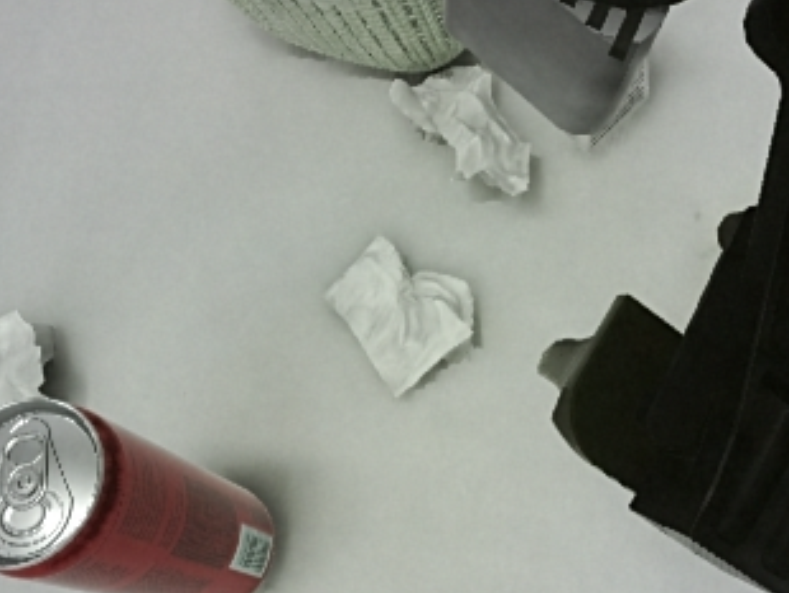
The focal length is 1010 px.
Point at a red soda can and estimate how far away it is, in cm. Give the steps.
Pixel: (209, 533)
Opposite edges: (92, 592), (125, 427)
Span in pixels = sqrt((125 - 92)**2 + (592 - 427)**2) = 168 px
True span ~ 5.8 cm
Distance from the camera = focal length * true span / span in pixels = 1010 * 5.8 / 168 = 34.9 cm
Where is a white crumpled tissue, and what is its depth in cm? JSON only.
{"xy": [449, 105], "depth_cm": 49.4}
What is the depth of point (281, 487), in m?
0.45
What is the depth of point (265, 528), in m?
0.43
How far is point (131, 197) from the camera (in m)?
0.52
